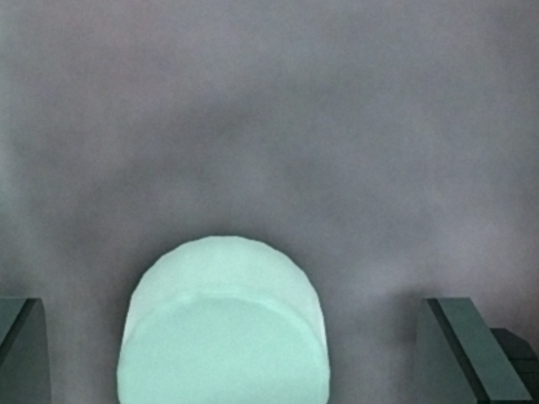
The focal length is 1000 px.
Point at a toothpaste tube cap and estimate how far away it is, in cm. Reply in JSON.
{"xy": [236, 343], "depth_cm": 14.3}
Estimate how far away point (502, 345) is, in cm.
14.3
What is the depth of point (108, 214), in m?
0.159
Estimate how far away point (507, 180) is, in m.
0.156
